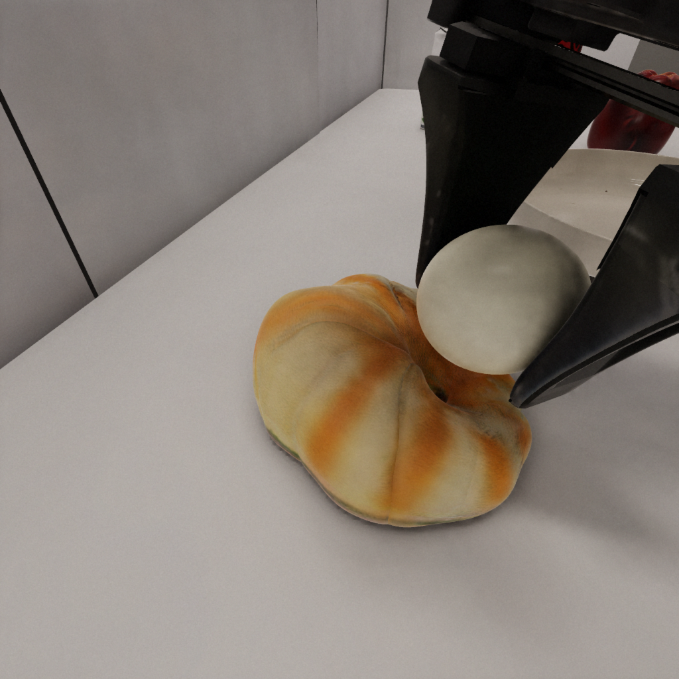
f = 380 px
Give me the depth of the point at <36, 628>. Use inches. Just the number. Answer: 4.1
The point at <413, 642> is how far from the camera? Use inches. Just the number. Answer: 4.0
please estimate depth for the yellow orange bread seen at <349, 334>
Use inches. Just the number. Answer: 4.9
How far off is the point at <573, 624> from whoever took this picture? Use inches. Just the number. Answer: 4.1
